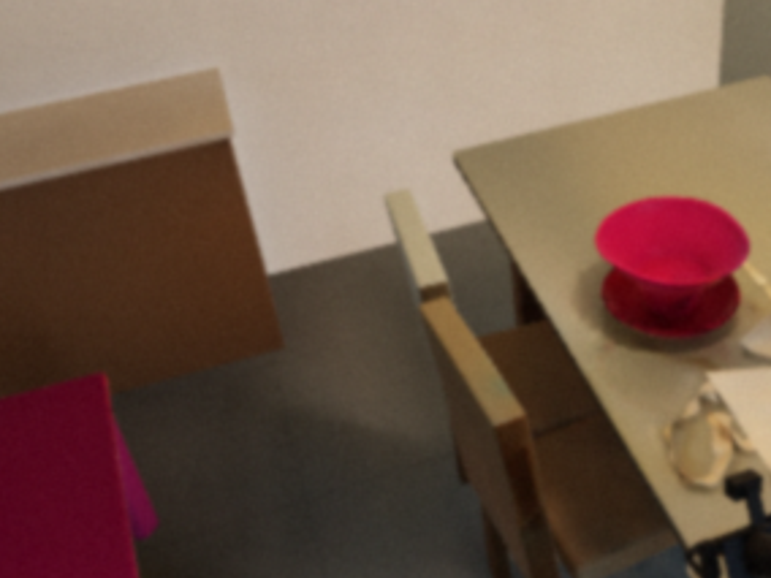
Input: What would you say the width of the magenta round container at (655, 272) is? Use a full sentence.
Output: From the image, the width of the magenta round container at (655, 272) is estimated at 0.7 feet.
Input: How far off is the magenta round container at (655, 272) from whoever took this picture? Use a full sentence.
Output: From where the picture was taken, the magenta round container at (655, 272) is about 6.1 feet away.
